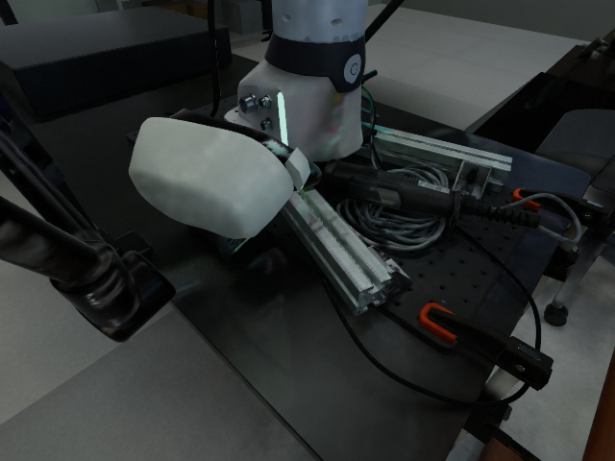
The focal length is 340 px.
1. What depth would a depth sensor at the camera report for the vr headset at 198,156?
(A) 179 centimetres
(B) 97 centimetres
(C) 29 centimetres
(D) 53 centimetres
(C)
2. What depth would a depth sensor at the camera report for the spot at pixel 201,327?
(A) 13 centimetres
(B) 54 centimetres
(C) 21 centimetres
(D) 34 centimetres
(D)
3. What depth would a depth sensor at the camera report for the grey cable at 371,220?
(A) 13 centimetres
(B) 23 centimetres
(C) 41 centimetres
(C)
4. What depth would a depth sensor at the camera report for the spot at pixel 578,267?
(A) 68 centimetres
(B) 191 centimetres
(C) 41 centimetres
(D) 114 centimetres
(D)
